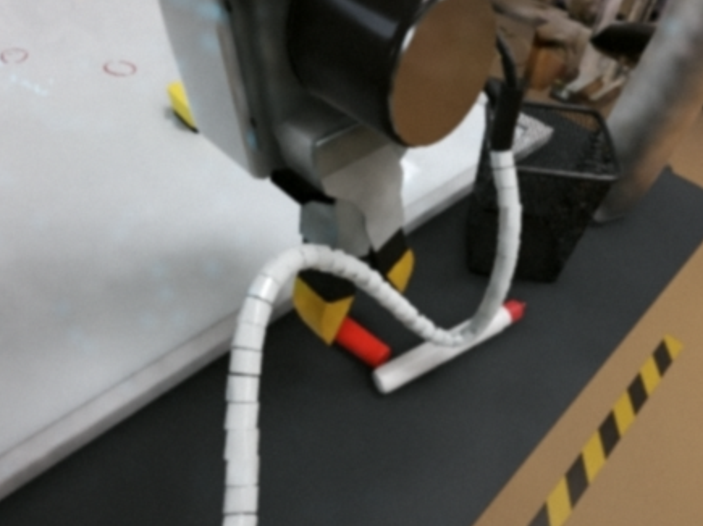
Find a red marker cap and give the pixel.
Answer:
(372,352)

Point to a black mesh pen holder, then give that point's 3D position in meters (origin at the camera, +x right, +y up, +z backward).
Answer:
(547, 271), at (0.153, -0.007, -0.349)

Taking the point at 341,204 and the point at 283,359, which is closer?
the point at 341,204

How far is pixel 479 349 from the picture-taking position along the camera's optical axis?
0.309m

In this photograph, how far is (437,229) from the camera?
0.384m

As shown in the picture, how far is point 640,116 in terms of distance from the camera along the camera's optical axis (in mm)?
313

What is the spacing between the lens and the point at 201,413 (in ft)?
0.936

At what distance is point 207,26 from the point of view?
0.519 feet

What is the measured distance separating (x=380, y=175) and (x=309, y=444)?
0.161 m

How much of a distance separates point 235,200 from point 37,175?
6.38 inches

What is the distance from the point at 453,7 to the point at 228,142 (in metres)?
0.105

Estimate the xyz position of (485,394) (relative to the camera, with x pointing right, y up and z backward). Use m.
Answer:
(0.086, -0.083, -0.287)

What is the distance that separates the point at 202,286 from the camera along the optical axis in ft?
1.102

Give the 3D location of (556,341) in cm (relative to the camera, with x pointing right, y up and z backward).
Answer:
(14.4, -5.4, -31.1)

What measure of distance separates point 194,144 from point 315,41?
1.073ft

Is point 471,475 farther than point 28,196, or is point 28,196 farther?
point 28,196

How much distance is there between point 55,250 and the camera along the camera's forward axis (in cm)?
35.9

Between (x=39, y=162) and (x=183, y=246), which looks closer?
(x=183, y=246)

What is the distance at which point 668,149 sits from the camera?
32.6 centimetres
